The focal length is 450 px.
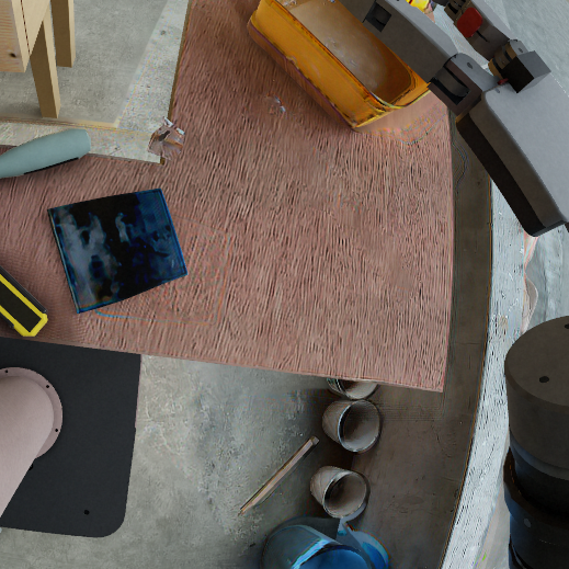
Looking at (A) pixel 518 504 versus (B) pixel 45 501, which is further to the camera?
(B) pixel 45 501

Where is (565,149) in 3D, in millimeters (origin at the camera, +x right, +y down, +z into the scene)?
(237, -119, 322)

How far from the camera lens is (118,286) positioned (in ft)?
1.161

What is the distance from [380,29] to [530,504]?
0.349m

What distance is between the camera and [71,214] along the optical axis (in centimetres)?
34.6

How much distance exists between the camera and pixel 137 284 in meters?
0.360

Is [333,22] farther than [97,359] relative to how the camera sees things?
No

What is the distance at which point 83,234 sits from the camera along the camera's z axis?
348mm

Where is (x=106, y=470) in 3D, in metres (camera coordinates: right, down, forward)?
(-0.347, 0.368, 0.789)

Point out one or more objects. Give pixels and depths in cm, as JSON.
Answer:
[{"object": "grey-brown pot", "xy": [333, 487], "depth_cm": 124.1}, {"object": "thin square sheet", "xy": [93, 236], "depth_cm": 35.1}, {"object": "blue bucket", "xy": [310, 561], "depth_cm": 118.5}]

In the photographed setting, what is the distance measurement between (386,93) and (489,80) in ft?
0.587

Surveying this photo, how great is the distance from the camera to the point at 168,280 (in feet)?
1.217

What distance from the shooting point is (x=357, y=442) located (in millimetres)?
1210

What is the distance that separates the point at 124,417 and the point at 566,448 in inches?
32.47

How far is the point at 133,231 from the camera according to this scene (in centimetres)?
36.5

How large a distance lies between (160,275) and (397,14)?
0.293m

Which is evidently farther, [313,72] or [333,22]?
[333,22]

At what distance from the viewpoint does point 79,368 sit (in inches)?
31.47
